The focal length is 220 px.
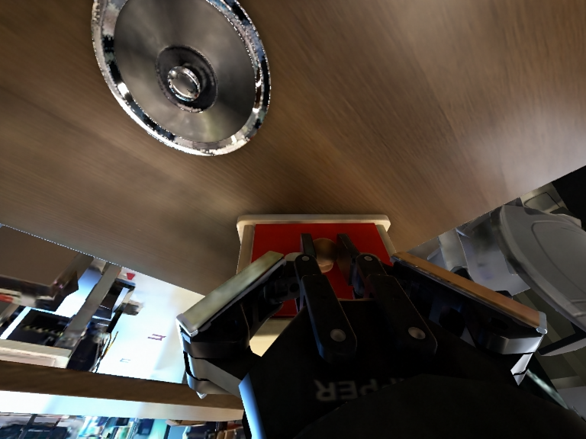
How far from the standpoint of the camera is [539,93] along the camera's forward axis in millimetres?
148

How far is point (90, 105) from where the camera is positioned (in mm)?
146

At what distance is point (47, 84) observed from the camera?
13.7 centimetres

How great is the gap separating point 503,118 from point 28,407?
45.1cm

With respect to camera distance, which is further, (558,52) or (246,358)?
(558,52)

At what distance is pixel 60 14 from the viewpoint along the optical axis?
11.6 centimetres

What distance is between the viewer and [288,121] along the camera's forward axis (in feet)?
0.513

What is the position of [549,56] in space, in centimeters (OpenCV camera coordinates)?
(15.3, -9.7, 13.4)

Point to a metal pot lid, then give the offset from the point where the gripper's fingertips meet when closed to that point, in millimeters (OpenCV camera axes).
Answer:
(156,50), offset (-98, -113, -48)

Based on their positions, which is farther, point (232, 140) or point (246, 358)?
point (232, 140)

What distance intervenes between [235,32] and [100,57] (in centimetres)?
7.8

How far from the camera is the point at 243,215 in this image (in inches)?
8.43

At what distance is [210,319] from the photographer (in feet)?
0.256

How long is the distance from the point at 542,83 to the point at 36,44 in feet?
0.992

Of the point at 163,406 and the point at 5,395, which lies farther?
the point at 163,406

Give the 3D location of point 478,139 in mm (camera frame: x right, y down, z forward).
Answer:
(140, -60, 169)

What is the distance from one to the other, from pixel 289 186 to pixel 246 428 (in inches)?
6.20

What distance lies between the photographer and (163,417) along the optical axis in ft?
0.916
